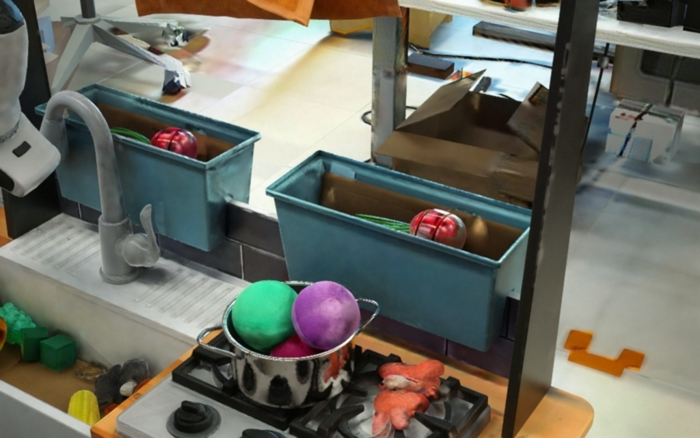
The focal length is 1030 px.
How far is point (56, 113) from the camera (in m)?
1.144
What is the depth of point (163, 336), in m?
1.132
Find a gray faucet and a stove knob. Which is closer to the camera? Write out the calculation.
Gray faucet: pixel (118, 269), depth ~ 118.2 cm
Stove knob: pixel (191, 413), depth ~ 95.1 cm
Depths: 95.1 < 118.2
Closer to the camera: stove knob
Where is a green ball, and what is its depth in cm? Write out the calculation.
Pixel: (262, 321)
Opposite edges: (262, 350), (266, 280)
Size in pixels = sqrt((266 - 262)**2 + (350 - 280)**2) = 70 px
Physical size ~ 6.6 cm
Depth = focal length * physical size / size in pixels = 1030 * 6.6 / 70 = 97.1 cm
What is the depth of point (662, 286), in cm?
222.4
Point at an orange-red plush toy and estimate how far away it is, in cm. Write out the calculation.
Pixel: (407, 380)
Opposite edges: (377, 394), (429, 404)
Size in pixels = sqrt((429 - 377)**2 + (404 - 394)**2) = 53 px
Physical size ~ 5.0 cm
Depth = focal length * physical size / size in pixels = 1030 * 5.0 / 53 = 97.2 cm
